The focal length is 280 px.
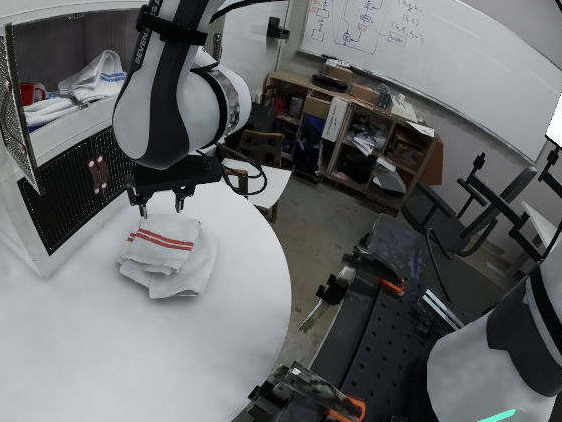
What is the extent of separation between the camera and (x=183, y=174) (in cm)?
37.5

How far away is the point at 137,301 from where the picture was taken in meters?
0.491

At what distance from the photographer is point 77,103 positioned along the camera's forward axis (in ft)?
1.552

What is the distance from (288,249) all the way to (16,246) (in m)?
1.502

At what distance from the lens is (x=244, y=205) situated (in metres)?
0.811

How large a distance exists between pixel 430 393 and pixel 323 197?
84.05 inches

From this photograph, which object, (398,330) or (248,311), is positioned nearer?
(398,330)

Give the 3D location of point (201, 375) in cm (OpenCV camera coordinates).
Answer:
(-13.5, 29.4, 41.8)

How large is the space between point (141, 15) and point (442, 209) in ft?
4.683

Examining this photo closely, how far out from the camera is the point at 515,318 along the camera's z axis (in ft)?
0.560

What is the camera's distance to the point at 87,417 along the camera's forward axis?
28.5cm

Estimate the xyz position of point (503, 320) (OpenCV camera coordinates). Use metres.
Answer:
(0.210, 0.093, 0.185)

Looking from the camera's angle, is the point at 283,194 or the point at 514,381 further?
the point at 283,194

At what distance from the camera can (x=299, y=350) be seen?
1238 mm

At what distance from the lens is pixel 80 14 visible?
0.319 metres

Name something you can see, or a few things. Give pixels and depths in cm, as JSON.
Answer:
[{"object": "white tea towel", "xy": [173, 243], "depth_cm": 60.0}, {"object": "white cloth", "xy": [191, 278], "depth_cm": 52.9}]

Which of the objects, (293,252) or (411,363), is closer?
(411,363)

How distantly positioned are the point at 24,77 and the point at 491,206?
5.952ft
